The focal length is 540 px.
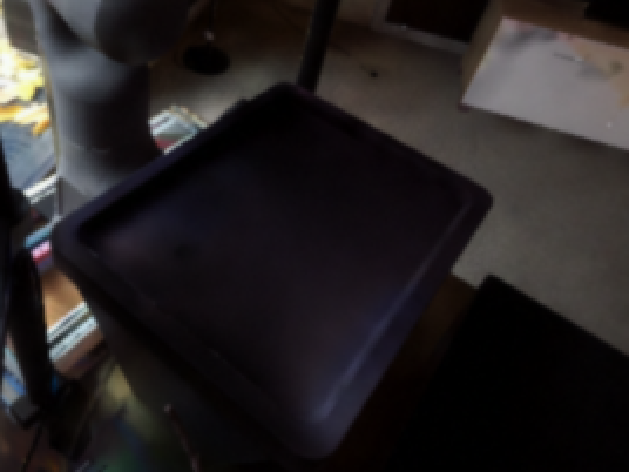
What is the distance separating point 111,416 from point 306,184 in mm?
336

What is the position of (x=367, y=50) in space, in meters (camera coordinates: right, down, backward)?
(0.254, -0.954, -2.667)

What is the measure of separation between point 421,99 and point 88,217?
2220 millimetres

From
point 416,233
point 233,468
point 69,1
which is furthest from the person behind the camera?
point 233,468

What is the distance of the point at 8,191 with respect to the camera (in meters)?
0.327

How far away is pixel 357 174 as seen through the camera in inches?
22.84

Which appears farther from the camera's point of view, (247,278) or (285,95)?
(285,95)

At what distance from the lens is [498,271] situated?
73.68 inches

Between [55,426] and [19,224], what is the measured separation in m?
0.323

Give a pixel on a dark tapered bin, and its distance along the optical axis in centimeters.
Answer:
[271,238], 49.5 centimeters

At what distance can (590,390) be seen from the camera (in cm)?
57.8

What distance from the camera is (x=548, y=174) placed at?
228.6 cm

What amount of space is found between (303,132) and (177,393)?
12.08 inches

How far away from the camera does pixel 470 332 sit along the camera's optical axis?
0.589 m

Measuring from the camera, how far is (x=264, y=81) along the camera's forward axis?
230.2cm

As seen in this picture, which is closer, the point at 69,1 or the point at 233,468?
the point at 69,1

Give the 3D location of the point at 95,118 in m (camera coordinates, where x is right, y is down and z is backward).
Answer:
(-0.245, -0.132, -0.558)

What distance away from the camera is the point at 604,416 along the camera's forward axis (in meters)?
0.563
